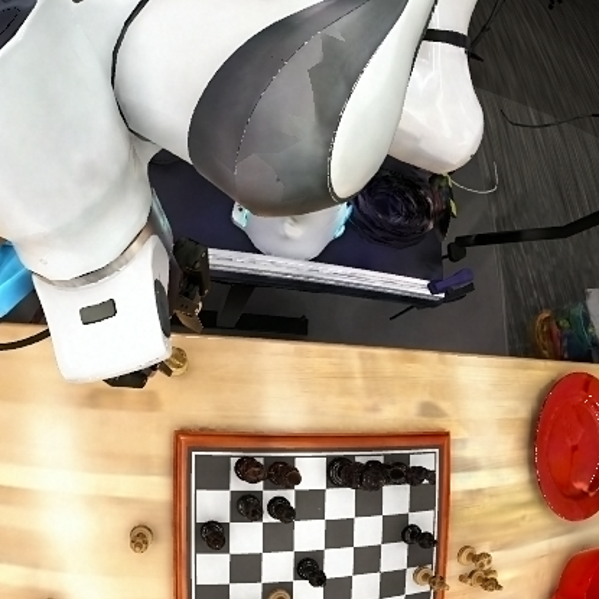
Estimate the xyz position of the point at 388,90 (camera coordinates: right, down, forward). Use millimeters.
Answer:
(35, -81, 160)

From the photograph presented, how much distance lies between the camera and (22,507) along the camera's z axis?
43.1cm

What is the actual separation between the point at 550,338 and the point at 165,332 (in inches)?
77.60

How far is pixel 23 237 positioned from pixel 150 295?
0.07 m

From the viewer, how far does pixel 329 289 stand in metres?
0.72

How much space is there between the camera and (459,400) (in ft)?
2.05

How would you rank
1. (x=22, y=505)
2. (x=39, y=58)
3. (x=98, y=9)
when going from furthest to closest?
(x=22, y=505) → (x=98, y=9) → (x=39, y=58)

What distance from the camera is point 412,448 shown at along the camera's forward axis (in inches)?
22.18

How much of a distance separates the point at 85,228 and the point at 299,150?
0.11 m

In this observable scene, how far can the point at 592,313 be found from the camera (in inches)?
67.44

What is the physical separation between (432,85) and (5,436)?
0.60m

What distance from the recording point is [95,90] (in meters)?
0.16

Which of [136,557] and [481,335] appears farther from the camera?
[481,335]

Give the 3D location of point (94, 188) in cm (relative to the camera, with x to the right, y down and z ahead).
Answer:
(-8.8, -5.0, 17.9)

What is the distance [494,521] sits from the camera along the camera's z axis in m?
0.59

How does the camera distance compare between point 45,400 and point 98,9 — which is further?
point 45,400

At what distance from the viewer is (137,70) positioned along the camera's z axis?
17.1cm
